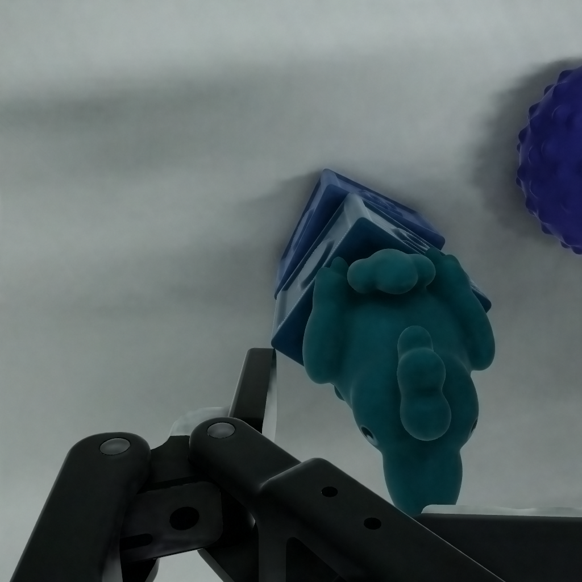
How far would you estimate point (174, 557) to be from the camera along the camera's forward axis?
1.223ft

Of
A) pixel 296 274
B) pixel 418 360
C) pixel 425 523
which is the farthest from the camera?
pixel 296 274

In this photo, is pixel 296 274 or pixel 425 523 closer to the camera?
pixel 425 523

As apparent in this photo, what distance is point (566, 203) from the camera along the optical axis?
23.6 cm

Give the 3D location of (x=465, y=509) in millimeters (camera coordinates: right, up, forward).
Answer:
(27, -34, 99)

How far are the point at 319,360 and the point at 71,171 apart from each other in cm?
18.6

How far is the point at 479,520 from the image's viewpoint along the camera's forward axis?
3.74 inches

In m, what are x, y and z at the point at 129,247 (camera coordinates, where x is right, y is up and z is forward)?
(-0.080, 0.022, 0.314)

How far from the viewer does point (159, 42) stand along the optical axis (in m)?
0.283

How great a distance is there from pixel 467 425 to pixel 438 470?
1.3 centimetres

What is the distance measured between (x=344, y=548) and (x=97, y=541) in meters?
0.035

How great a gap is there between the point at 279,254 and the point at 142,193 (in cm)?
7.3

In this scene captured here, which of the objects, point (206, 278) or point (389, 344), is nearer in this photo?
point (389, 344)

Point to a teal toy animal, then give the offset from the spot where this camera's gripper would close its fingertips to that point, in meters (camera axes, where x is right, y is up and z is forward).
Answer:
(402, 378), offset (-0.014, -0.001, -0.030)

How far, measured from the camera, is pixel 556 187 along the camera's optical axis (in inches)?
9.39

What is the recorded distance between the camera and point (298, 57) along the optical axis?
0.933 feet

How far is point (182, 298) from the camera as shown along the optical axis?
1.055 ft

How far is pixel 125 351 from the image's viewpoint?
0.331m
